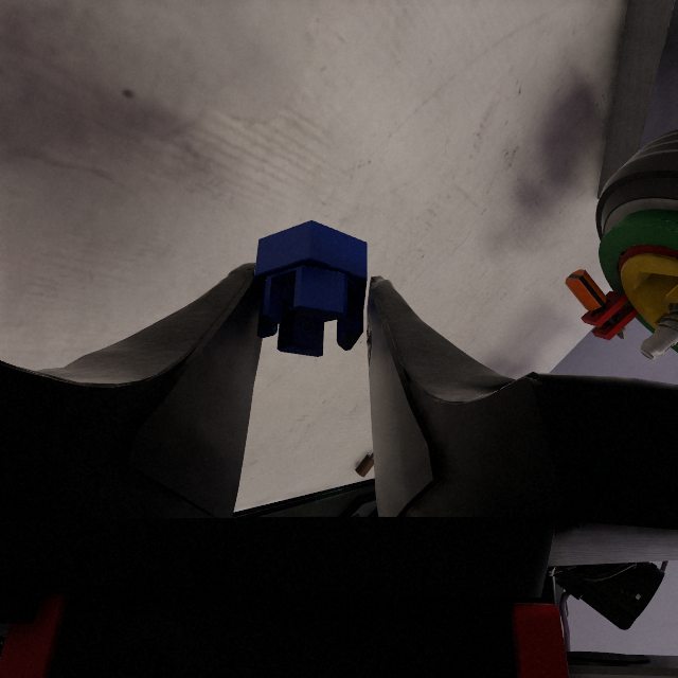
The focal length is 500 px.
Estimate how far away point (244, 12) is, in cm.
16.1
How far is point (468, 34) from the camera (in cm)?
22.5
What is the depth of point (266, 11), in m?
0.165
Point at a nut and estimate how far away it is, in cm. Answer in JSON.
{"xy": [316, 270], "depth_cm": 12.3}
